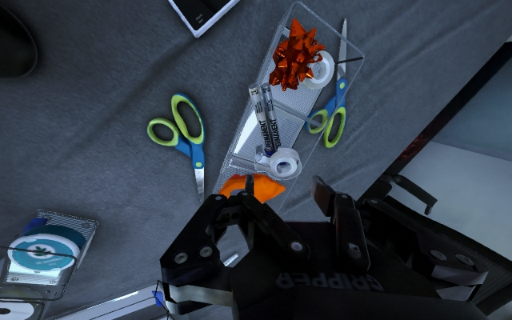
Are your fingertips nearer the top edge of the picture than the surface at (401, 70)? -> no
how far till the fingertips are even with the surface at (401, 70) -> roughly 190 mm
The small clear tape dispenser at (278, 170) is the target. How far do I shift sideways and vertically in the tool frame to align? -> right by 13 mm; down by 28 mm
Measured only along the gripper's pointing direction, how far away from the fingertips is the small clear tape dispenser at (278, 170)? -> roughly 100 mm
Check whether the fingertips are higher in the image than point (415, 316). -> yes
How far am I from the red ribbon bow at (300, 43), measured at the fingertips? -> roughly 160 mm
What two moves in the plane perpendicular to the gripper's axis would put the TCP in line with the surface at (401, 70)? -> right by 258 mm; up by 142 mm
